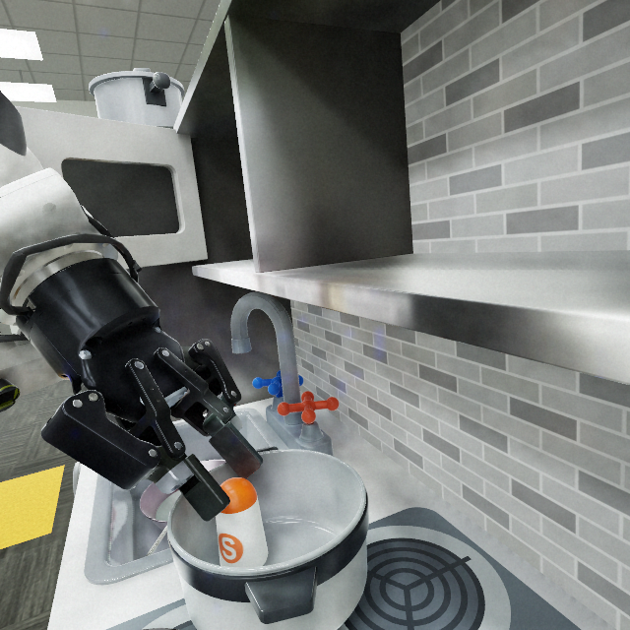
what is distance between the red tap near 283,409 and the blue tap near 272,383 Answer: About 7.2 cm.
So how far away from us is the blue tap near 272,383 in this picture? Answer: About 49.3 cm.
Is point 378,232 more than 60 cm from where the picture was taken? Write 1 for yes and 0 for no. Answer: 0
